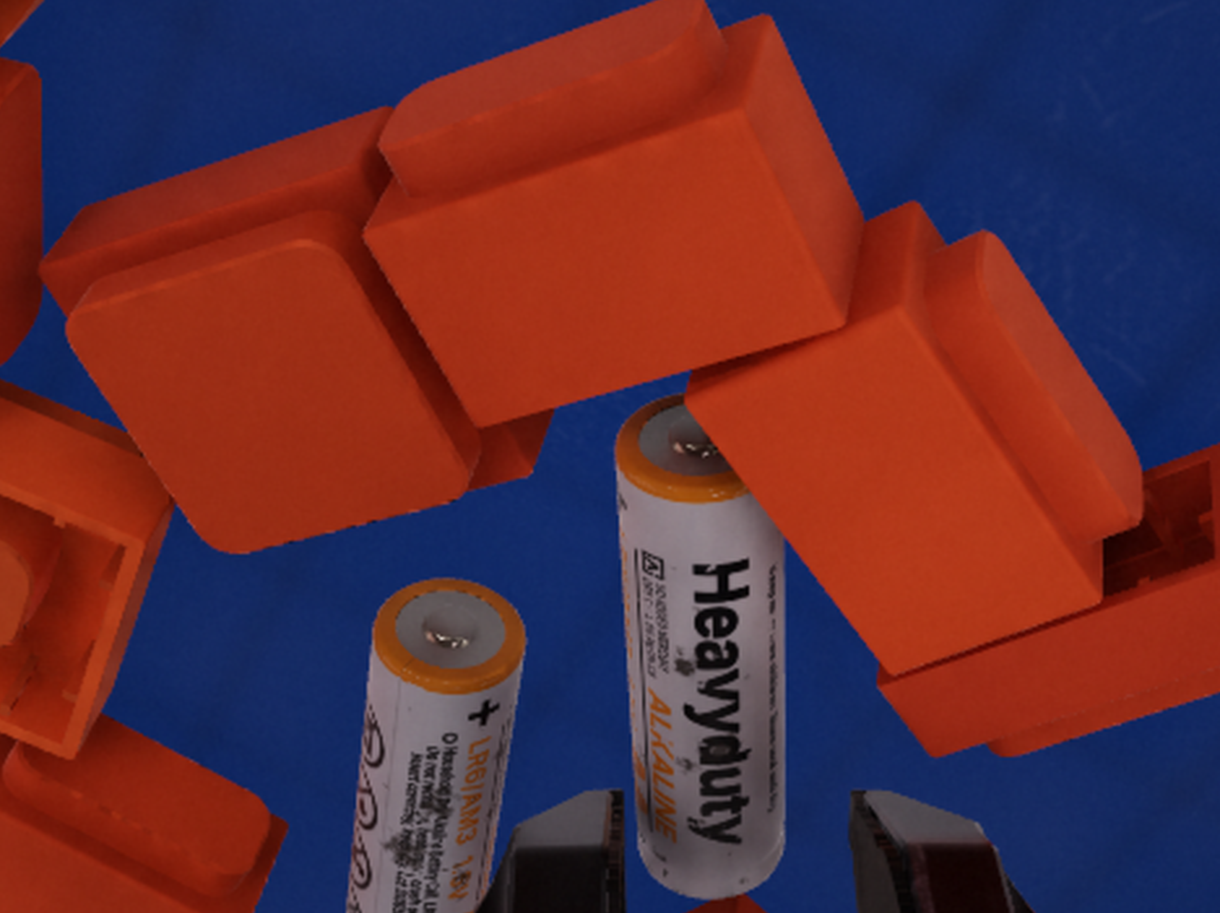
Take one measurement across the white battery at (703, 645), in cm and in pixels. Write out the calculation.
Physical size ≈ 1.3 cm
Opposite edges: (627, 650), (782, 641)
Apparent size = sqrt((782 - 627)^2 + (650 - 641)^2) = 155 px
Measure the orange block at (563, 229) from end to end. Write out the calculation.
Physical size ≈ 3.4 cm
Opposite edges: (395, 289), (826, 136)
Apparent size = sqrt((826 - 395)^2 + (289 - 136)^2) = 457 px
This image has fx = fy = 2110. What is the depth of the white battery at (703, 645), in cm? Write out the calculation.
Distance from the camera = focal length * physical size / apparent size = 2110 * 1.3 / 155 = 17.7 cm
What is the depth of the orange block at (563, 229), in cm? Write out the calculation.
Distance from the camera = focal length * physical size / apparent size = 2110 * 3.4 / 457 = 15.7 cm
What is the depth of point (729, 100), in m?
0.146
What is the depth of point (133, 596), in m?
0.189
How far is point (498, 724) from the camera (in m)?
0.191
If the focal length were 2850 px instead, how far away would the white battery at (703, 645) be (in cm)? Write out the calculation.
Distance from the camera = focal length * physical size / apparent size = 2850 * 1.3 / 155 = 23.9 cm
